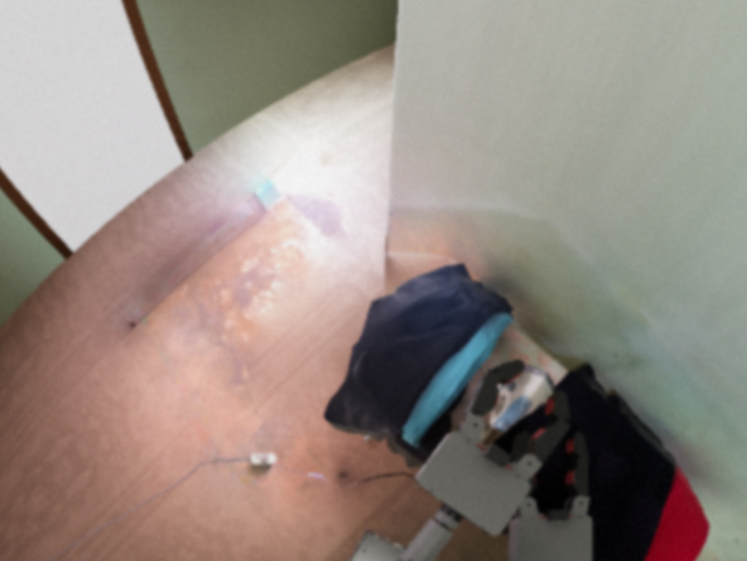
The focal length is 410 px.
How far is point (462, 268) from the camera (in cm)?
107.8
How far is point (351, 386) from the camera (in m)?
0.966
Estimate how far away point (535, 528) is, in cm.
72.7
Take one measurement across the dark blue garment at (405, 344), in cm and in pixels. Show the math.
True size ≈ 54.2 cm
Endpoints: (330, 424), (470, 276)
Size in pixels = √((470 − 330)² + (424 − 276)²) = 204 px
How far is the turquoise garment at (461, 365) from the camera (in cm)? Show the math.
True size ≈ 38.4 cm
Endpoints: (403, 439), (505, 311)
Size in pixels = √((505 − 403)² + (439 − 311)²) = 164 px
Depth = focal length × true size ÷ size in pixels = 410 × 38.4 ÷ 164 = 96.0 cm
